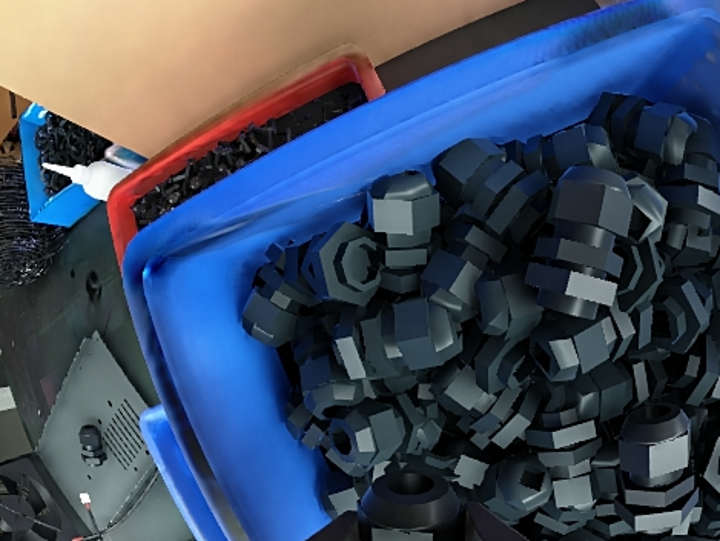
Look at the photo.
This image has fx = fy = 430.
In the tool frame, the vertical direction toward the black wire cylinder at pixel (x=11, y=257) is up.
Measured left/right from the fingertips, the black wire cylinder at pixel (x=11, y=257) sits 13.4 inches left.
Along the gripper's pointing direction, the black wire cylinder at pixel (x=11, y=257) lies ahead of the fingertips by 6.6 inches.
